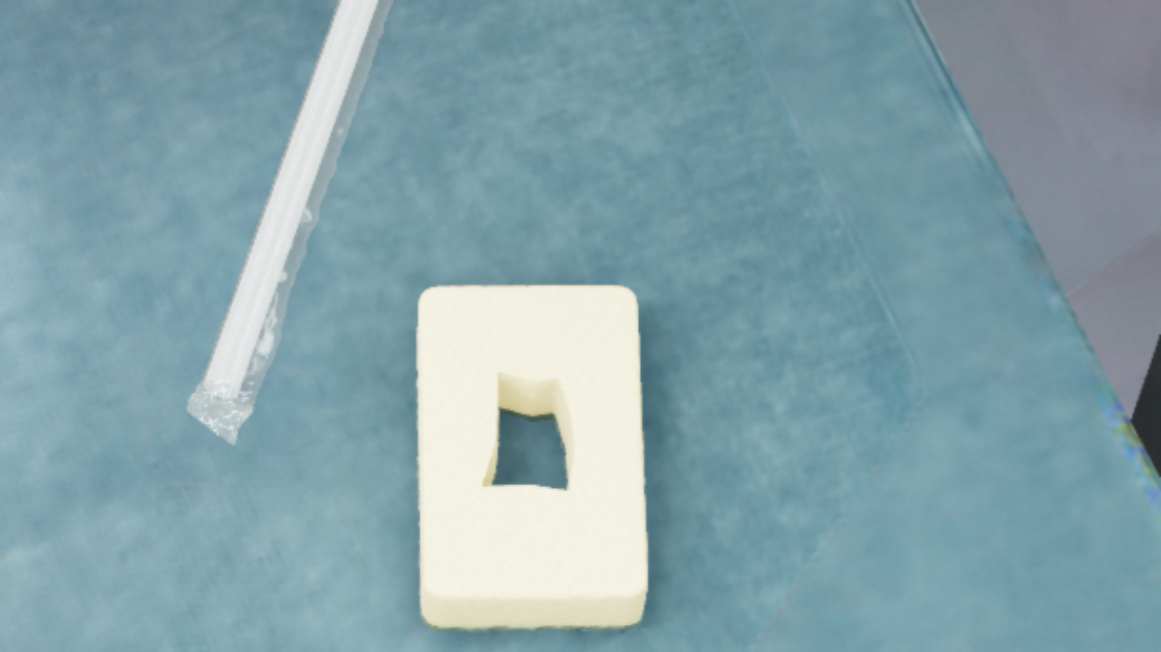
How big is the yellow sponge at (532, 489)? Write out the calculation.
Actual size ≈ 11.2 cm
Edges: (532, 287), (532, 632)
Size in the image = 632 - 287 = 345 px
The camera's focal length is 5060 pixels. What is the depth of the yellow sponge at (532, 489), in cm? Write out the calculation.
Distance = focal length · actual size / size in the image = 5060 · 11.2 / 345 = 164.3 cm
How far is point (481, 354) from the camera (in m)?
1.61
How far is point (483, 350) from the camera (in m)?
1.62
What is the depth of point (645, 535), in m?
1.59
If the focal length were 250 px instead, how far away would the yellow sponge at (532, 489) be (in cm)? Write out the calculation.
Distance = focal length · actual size / size in the image = 250 · 11.2 / 345 = 8.1 cm
